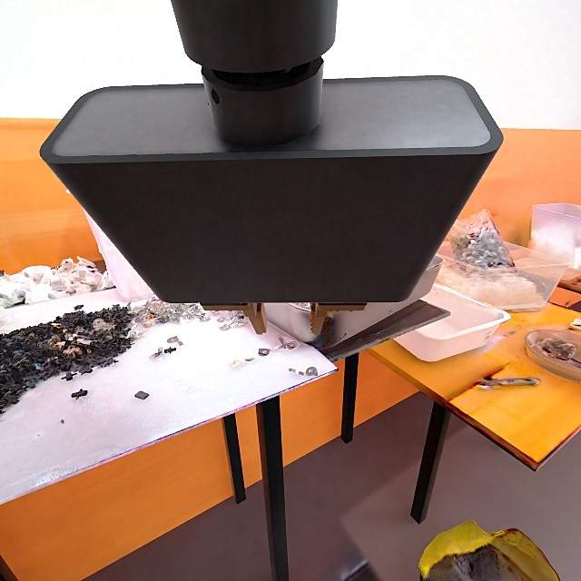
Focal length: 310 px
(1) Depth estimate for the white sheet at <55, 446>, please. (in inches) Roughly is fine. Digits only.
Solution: 8
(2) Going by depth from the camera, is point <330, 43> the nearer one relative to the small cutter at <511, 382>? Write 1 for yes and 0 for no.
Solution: 1
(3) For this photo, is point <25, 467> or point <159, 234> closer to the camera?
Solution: point <159, 234>
